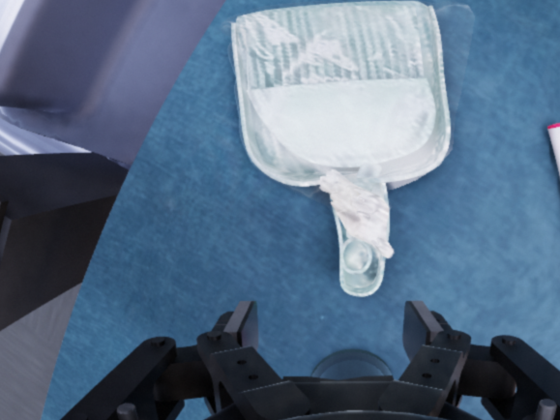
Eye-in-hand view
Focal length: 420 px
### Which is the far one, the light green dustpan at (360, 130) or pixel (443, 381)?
the light green dustpan at (360, 130)

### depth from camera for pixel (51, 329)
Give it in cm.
118.1 centimeters

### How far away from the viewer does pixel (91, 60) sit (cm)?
45.0 centimeters

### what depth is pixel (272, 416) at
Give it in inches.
3.0 inches

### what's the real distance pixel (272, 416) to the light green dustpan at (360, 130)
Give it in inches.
8.7 inches

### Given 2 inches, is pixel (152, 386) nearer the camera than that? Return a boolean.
false

